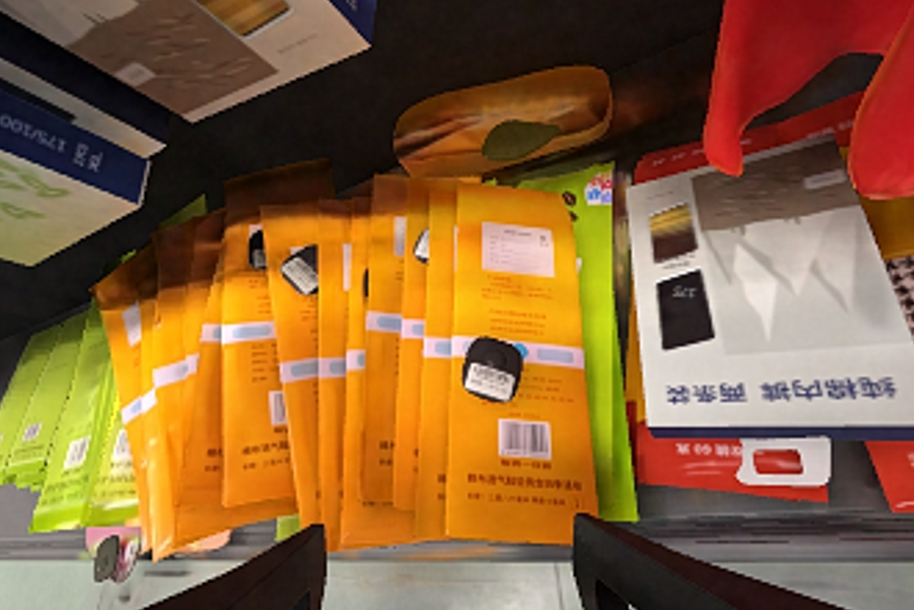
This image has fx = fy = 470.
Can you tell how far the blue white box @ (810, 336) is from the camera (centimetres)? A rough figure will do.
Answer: 27 centimetres
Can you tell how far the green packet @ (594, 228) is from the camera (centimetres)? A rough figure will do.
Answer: 40 centimetres
